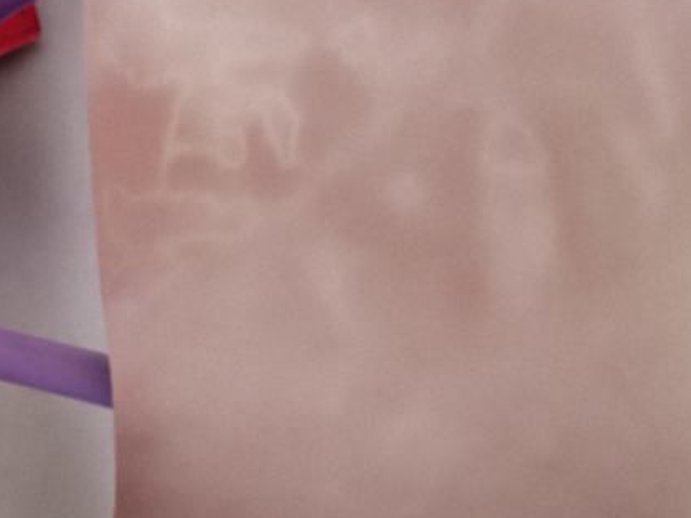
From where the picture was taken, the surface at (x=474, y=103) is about 7.0cm away.
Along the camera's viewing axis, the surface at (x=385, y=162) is 7.2cm out.
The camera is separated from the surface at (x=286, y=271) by 7.7cm.
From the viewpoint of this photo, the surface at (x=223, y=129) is 7.5cm away.
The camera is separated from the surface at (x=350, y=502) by 8.0cm.
